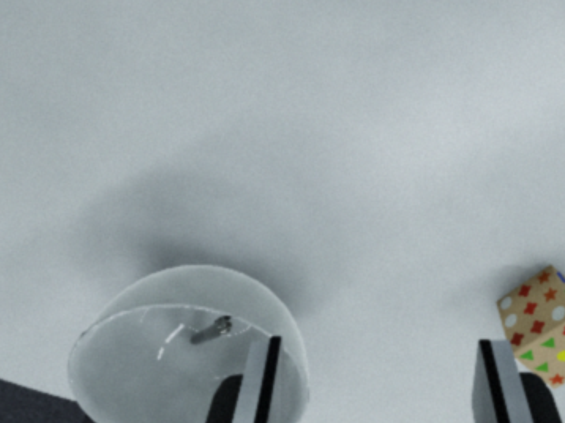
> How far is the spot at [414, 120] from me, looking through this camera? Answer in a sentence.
The spot at [414, 120] has a depth from the camera of 13.7 inches.
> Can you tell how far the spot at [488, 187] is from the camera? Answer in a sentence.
The z-distance from the camera to the spot at [488, 187] is 14.5 inches.
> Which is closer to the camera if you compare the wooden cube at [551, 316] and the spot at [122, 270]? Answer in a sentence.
Of the spot at [122, 270] and the wooden cube at [551, 316], the one nearer the lens is the wooden cube at [551, 316].
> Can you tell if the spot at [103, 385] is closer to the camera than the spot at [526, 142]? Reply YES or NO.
NO
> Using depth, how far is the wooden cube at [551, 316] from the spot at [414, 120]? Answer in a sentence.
The actual distance between the wooden cube at [551, 316] and the spot at [414, 120] is close to 6.6 inches.
